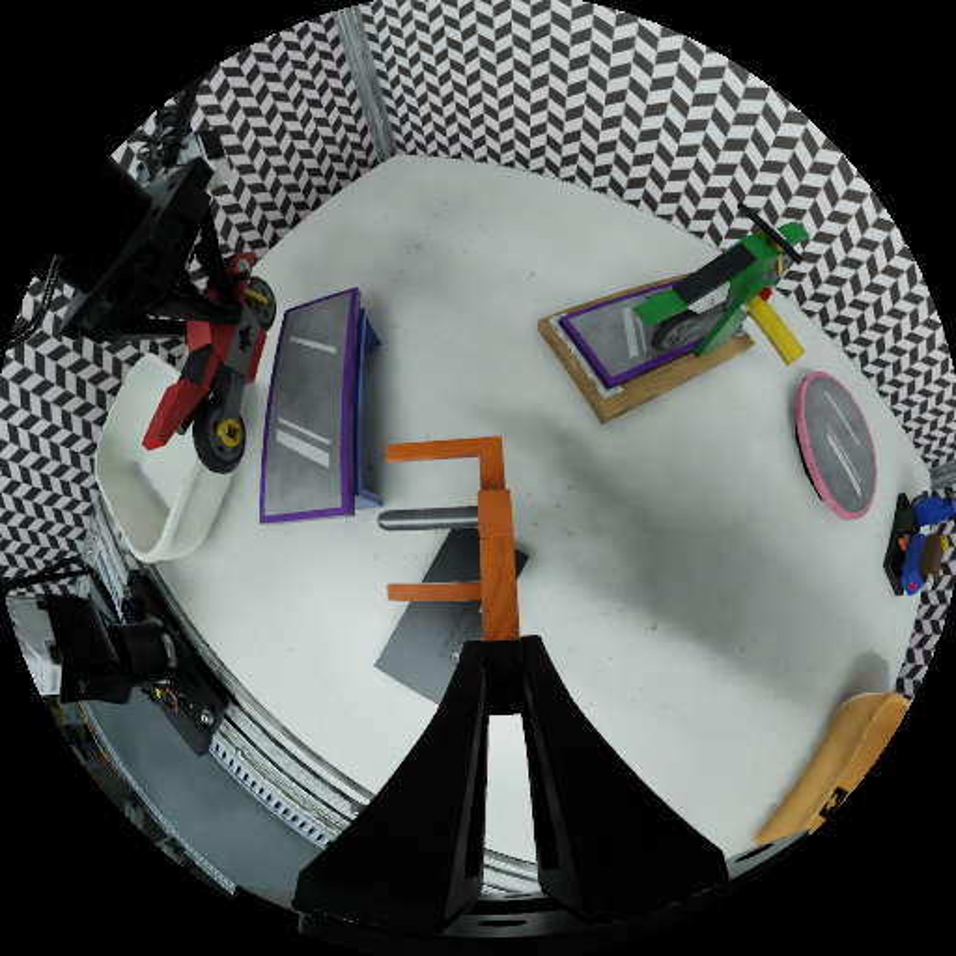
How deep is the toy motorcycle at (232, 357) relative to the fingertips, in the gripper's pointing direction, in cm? About 11.5 cm.
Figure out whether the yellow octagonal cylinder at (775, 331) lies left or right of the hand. Right.
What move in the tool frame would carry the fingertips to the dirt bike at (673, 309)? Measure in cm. Right: 11.1 cm, up: 10.9 cm and forward: 13.3 cm.
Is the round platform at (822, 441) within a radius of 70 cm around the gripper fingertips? Yes.
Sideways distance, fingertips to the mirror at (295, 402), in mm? Left: 135 mm.
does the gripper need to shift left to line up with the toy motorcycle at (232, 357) Yes.
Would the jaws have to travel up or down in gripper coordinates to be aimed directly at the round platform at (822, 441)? Up.
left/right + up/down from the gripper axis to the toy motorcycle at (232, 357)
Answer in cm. Left: 16.0 cm and up: 8.4 cm.
